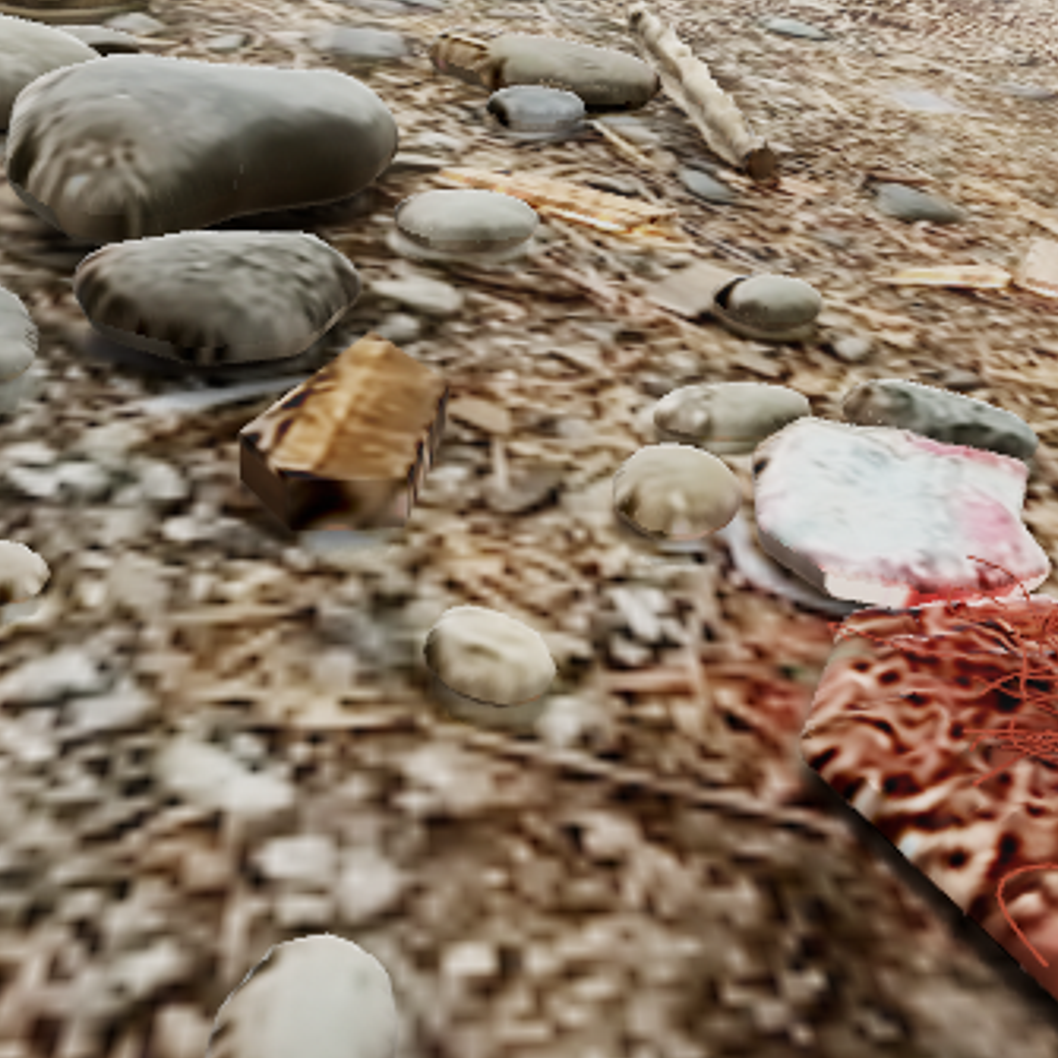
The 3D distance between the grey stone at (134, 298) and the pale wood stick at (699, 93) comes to 31.8cm.
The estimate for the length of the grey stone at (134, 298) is 7.2cm.
